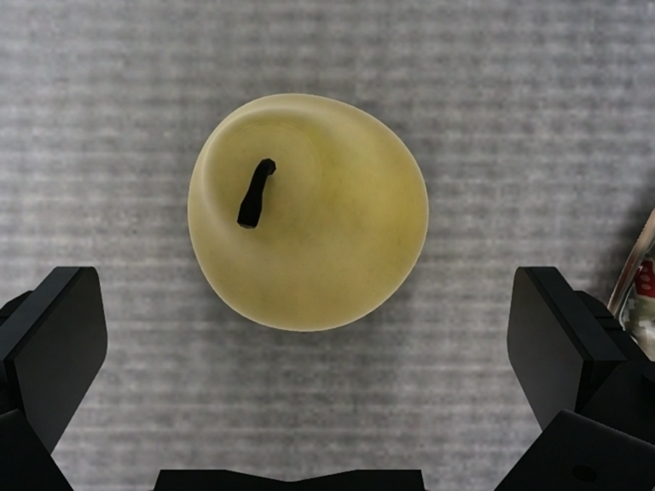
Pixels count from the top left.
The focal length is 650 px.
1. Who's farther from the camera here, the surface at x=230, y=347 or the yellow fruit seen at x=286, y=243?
the surface at x=230, y=347
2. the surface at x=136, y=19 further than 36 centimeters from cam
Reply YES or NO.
NO
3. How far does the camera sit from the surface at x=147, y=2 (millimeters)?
236 millimeters
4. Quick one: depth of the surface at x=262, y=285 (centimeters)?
18.0 centimeters
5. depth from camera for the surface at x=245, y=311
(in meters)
0.198 meters
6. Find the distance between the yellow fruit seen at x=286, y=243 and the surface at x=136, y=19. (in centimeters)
13.1 centimeters
